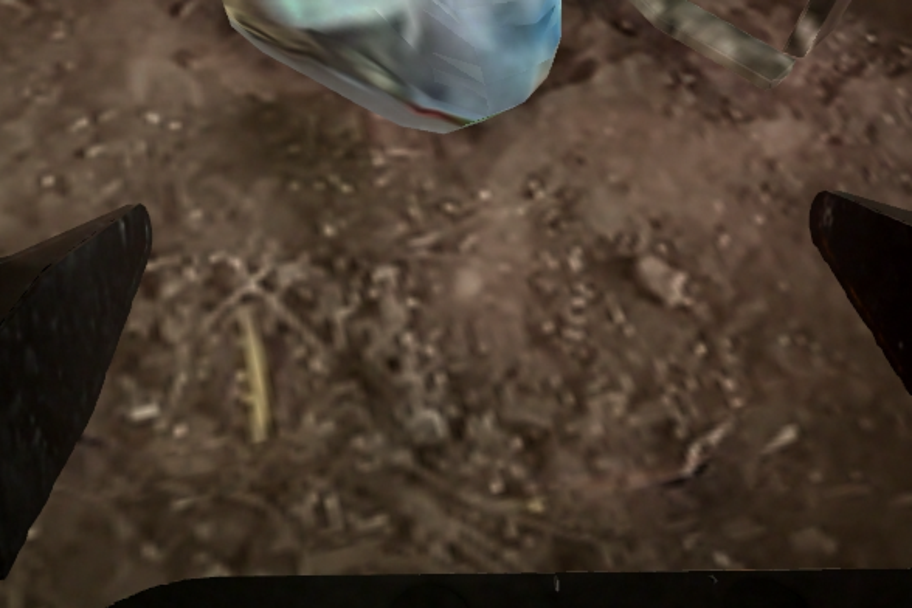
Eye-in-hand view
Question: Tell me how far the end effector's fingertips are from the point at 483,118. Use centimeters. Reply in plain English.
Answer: About 7.1 cm.

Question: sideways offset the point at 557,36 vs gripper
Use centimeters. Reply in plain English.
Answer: From here, 2.6 cm right.

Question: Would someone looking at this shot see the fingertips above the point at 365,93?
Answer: No.

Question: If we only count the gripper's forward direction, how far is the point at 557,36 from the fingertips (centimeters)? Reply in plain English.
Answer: About 7.8 cm, forward only.

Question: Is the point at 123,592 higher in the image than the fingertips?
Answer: No.

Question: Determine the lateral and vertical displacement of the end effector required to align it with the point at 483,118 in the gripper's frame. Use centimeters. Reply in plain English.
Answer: The gripper should go 0.8 cm right and 1.1 cm down.

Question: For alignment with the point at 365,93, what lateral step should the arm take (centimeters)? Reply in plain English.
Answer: Around 2.1 cm left.

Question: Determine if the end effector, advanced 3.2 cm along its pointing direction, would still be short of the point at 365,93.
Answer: Yes

